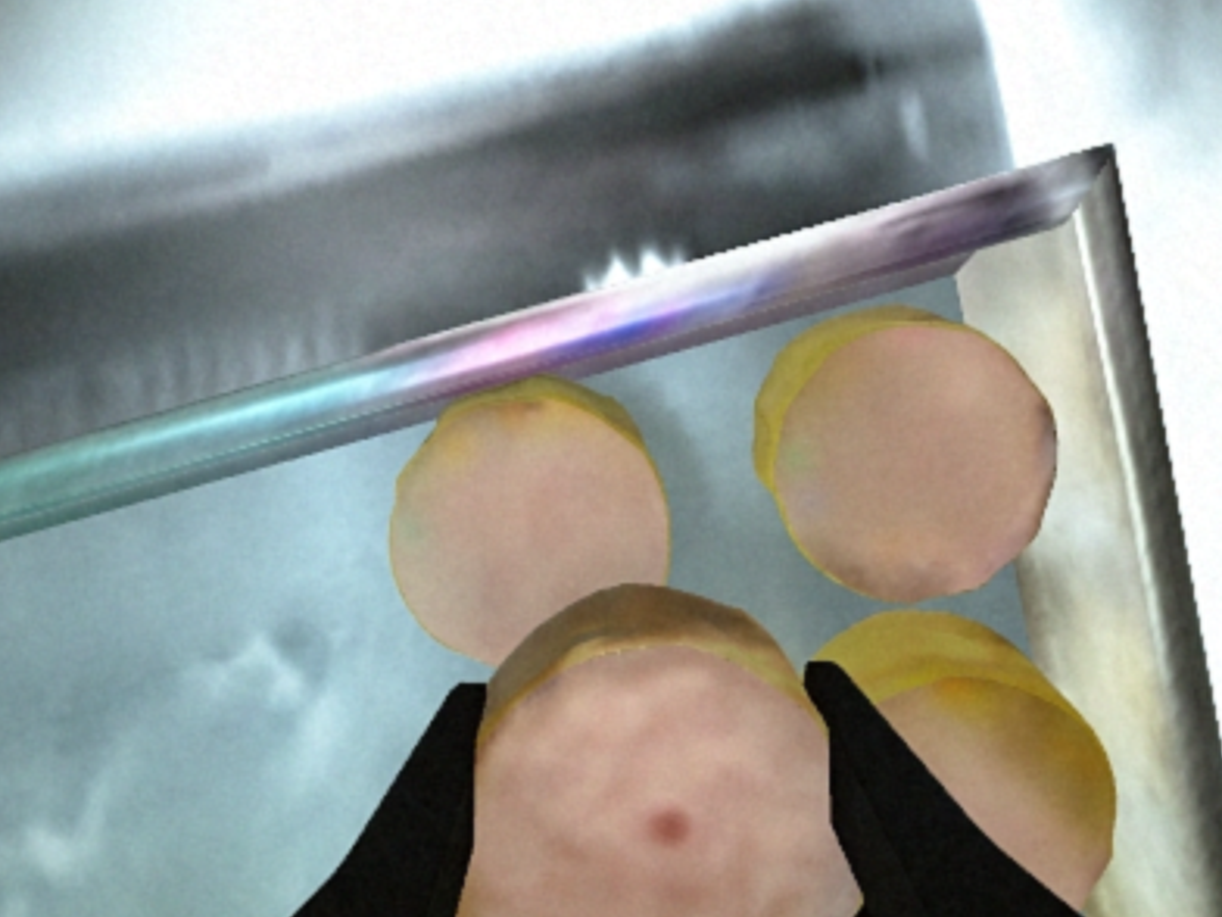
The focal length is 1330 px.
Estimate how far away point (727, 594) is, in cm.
20.0
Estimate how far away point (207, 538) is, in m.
0.200
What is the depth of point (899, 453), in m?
0.165
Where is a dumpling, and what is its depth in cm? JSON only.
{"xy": [865, 466], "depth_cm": 16.5}
